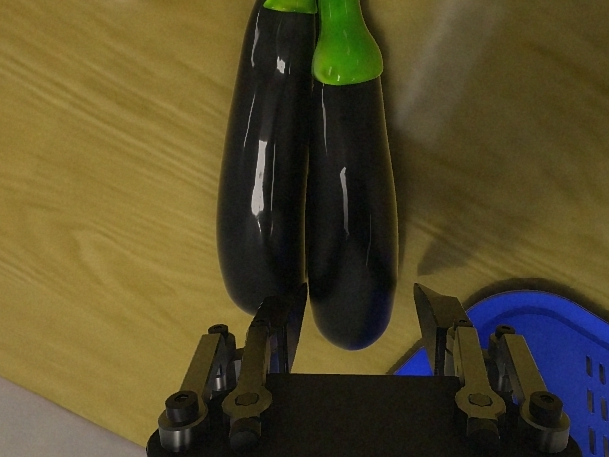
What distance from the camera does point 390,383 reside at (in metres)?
0.107

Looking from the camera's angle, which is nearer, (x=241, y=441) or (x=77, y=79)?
(x=241, y=441)

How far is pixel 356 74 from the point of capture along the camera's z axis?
14.6cm

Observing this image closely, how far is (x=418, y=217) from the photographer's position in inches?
7.63

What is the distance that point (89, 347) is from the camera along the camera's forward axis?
0.331 metres

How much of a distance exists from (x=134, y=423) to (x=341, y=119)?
33.4cm

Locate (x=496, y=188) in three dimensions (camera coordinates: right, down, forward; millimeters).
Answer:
(86, -18, 175)

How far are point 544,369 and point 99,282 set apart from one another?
0.874ft

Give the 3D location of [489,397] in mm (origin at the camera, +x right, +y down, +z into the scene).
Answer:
(42, 38, 88)

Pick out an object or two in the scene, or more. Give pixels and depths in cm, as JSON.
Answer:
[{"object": "dark purple eggplant", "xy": [345, 95], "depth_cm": 15.1}, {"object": "blue plastic basket", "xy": [547, 337], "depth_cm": 17.8}]

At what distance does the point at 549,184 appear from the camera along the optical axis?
16.6 cm

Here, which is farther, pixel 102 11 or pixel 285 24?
pixel 102 11

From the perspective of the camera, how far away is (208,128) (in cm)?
20.8

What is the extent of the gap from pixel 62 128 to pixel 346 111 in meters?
0.163

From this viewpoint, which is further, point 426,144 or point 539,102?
point 426,144

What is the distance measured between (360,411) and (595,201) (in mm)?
140

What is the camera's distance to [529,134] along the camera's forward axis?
0.525ft

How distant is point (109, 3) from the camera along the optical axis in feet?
0.636
